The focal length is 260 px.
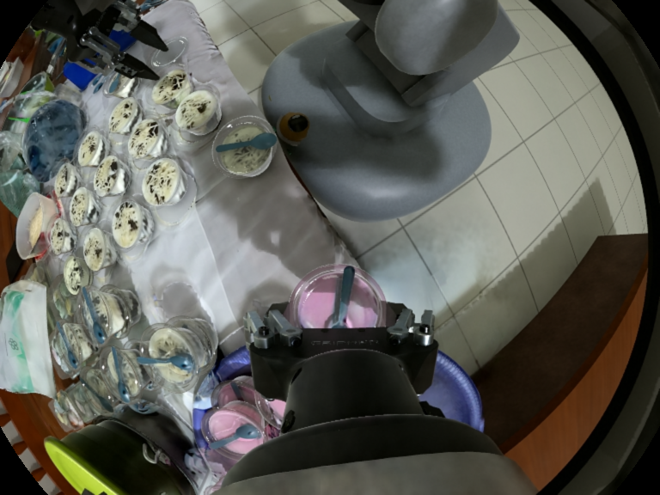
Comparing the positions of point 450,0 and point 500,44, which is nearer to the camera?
point 450,0

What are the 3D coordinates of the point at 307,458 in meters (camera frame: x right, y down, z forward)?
(-0.004, 0.033, 0.031)

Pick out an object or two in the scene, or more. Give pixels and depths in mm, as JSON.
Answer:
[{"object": "open dessert cup", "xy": [167, 186], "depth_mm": 277}, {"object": "lidded dessert cup", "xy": [94, 382], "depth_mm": 220}]

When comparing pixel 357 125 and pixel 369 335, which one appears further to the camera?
pixel 357 125

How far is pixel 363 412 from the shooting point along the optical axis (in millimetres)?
53

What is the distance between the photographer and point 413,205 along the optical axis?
53.0 centimetres

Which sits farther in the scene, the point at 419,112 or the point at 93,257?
the point at 419,112

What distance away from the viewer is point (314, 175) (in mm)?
516

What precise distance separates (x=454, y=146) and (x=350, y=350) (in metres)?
0.560

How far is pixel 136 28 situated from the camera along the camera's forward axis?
156 mm

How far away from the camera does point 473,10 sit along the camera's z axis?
12.9cm

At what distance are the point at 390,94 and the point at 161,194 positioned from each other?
1.381 ft

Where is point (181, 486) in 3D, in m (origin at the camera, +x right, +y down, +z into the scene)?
(-0.212, 0.343, 0.211)

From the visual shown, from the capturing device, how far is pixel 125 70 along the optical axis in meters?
0.164

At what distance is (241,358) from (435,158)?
0.516m

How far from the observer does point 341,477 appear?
0.079ft

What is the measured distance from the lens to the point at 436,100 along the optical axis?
0.423 meters

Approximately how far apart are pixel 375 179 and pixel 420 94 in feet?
0.620
